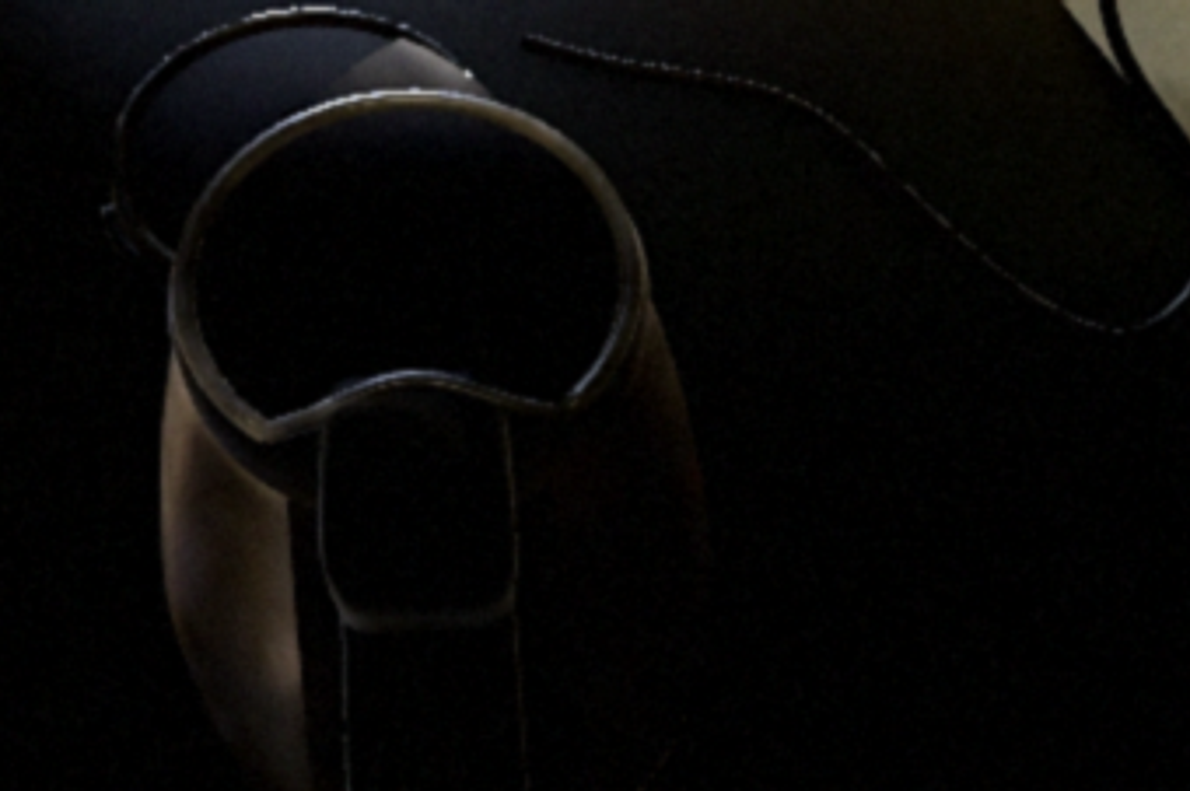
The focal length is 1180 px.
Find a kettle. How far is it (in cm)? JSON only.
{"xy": [362, 593], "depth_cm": 17.8}
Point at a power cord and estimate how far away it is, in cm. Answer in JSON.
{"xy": [673, 75], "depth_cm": 48.9}
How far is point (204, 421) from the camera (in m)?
0.203
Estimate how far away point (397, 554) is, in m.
0.175
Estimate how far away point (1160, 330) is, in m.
0.430
